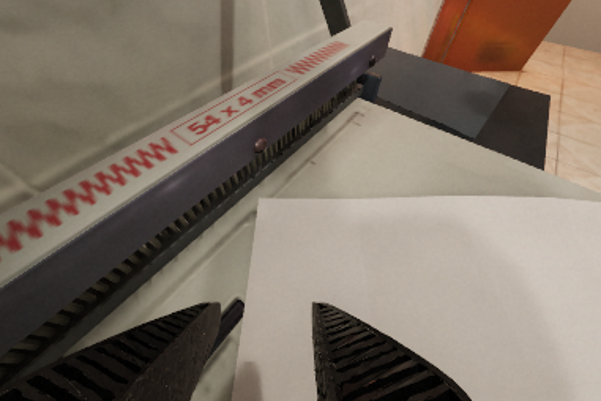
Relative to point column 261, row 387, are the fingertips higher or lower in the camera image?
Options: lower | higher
higher
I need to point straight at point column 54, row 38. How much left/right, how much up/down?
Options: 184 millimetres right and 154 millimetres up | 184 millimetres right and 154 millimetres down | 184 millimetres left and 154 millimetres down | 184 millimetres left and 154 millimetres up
184 millimetres left and 154 millimetres up
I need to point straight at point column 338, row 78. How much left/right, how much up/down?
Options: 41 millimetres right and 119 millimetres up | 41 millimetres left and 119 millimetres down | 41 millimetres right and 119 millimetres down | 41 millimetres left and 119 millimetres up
41 millimetres right and 119 millimetres up
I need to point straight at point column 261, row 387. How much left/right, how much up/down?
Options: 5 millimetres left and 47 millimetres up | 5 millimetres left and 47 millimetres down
5 millimetres left and 47 millimetres down
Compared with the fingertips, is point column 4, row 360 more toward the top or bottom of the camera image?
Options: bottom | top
bottom
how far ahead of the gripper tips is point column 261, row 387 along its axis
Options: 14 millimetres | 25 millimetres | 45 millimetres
14 millimetres
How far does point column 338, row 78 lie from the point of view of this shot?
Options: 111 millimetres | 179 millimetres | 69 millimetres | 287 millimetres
179 millimetres
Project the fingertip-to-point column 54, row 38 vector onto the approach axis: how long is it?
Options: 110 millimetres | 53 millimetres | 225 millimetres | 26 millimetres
110 millimetres
